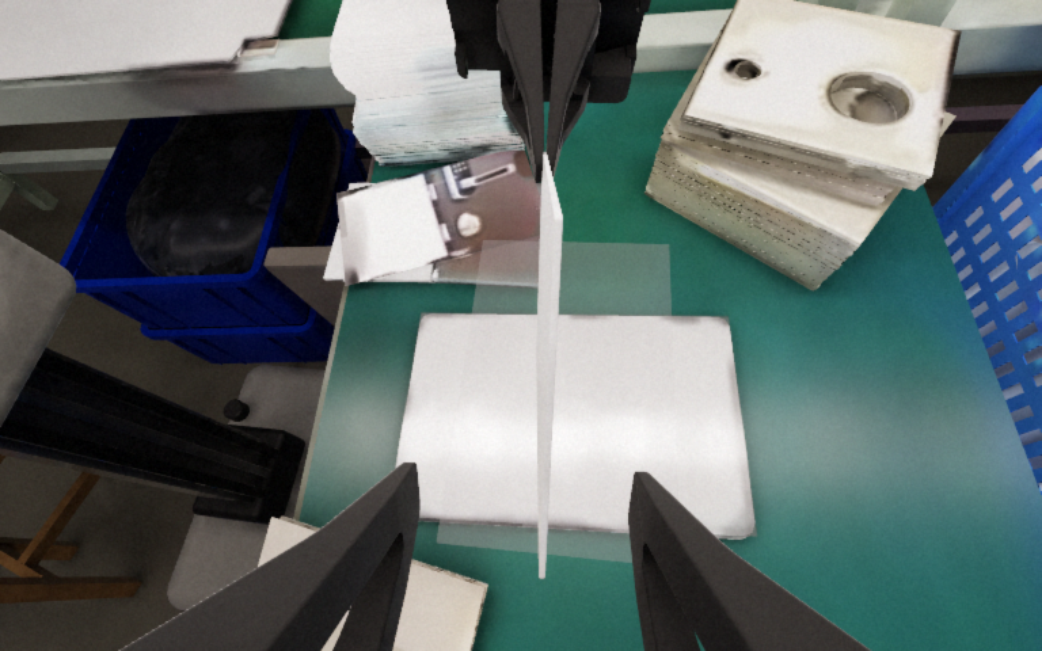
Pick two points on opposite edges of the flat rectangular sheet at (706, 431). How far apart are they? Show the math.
Real span ≈ 16.5 cm
Opposite edges: (692, 314), (720, 534)
Span in pixels = √((720 − 692)² + (534 − 314)²) = 222 px
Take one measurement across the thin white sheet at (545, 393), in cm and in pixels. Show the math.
Real span ≈ 11.8 cm
Opposite edges: (540, 579), (552, 177)
Span in pixels = √((552 − 540)² + (579 − 177)²) = 402 px
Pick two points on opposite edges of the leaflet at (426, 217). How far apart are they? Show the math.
Real span ≈ 19.5 cm
Opposite edges: (340, 239), (537, 189)
Span in pixels = √((537 − 340)² + (239 − 189)²) = 203 px
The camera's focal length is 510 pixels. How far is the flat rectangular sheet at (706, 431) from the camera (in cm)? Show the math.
Depth = focal length × real span ÷ span in pixels = 510 × 16.5 ÷ 222 = 37.9 cm
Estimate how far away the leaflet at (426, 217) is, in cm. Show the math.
Depth = focal length × real span ÷ span in pixels = 510 × 19.5 ÷ 203 = 49.0 cm
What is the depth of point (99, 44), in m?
0.624
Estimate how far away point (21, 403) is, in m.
0.501
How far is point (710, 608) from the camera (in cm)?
6.7
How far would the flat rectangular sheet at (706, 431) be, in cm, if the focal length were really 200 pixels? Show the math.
Depth = focal length × real span ÷ span in pixels = 200 × 16.5 ÷ 222 = 14.9 cm
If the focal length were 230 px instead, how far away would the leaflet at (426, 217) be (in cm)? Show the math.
Depth = focal length × real span ÷ span in pixels = 230 × 19.5 ÷ 203 = 22.1 cm
